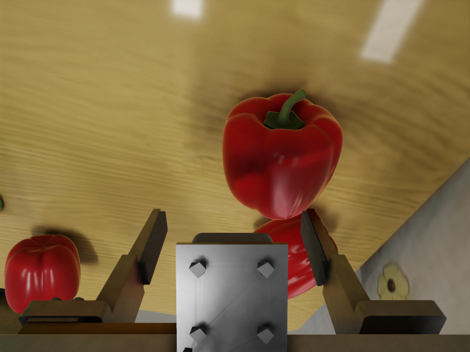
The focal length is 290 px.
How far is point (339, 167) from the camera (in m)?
0.260
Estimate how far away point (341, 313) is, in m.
0.114
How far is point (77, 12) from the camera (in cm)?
18.7
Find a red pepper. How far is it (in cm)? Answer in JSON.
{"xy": [278, 165], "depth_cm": 16.1}
